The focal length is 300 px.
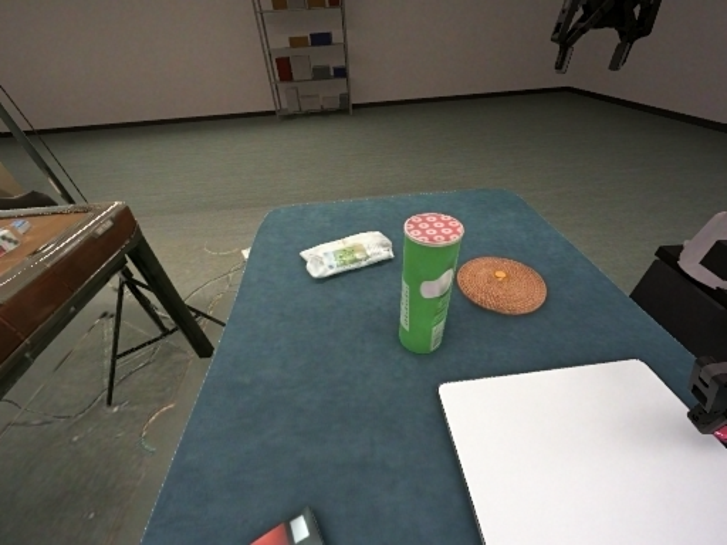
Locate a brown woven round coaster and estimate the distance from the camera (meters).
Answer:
[531, 294], 0.534 meters

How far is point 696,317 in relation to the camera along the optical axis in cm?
53.4

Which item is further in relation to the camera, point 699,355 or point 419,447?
point 699,355

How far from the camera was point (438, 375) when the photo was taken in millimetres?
431

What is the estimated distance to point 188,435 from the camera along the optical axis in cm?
38.6

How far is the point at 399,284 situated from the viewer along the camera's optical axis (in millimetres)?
585

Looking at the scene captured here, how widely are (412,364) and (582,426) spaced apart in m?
0.215

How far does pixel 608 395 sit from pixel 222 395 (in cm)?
51.9

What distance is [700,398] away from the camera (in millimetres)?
275

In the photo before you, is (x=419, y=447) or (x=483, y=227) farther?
(x=483, y=227)

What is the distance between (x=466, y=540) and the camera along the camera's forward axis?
0.961 feet

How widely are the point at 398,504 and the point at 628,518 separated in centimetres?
22.3

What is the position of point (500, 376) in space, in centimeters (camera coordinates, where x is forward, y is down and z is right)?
(41.4, 14.4, 19.0)

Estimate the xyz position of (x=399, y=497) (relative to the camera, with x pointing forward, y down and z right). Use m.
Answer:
(0.322, 0.242, 0.039)

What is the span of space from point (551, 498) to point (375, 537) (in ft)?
0.603

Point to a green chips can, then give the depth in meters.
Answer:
[421,305], 0.395 meters

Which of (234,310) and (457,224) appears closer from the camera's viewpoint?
(457,224)

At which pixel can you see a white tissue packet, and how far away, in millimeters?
(323,254), 618 millimeters

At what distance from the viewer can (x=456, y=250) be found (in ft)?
1.147

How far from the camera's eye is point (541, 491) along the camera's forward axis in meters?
0.312
